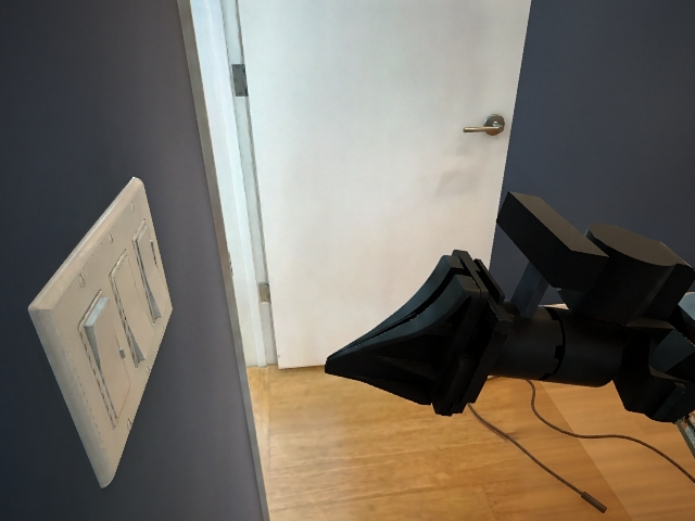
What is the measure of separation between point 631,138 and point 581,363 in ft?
5.85

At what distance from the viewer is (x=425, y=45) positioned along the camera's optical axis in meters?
1.36

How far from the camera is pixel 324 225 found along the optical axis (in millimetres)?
1602

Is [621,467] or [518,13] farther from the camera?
[621,467]

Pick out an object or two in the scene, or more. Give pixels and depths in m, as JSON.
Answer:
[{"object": "switch paddle", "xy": [155, 293], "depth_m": 0.332}, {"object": "wall light switch", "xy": [57, 307], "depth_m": 0.204}]

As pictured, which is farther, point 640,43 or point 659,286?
point 640,43

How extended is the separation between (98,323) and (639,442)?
182.7 centimetres

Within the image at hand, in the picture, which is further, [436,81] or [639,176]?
[639,176]

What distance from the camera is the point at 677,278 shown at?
315 mm

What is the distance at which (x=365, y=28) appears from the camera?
1320 mm

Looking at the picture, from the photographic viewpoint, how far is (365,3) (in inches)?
50.79

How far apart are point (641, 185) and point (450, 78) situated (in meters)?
1.01

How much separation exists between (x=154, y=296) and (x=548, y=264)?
0.847 feet

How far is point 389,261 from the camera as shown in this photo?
1702 mm

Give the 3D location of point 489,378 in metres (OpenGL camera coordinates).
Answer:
(0.548, -0.456, -1.844)

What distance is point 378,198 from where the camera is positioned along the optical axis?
62.07 inches

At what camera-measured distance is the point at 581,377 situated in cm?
34.5

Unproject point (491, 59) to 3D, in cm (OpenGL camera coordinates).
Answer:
(42.3, 59.2, -140.1)
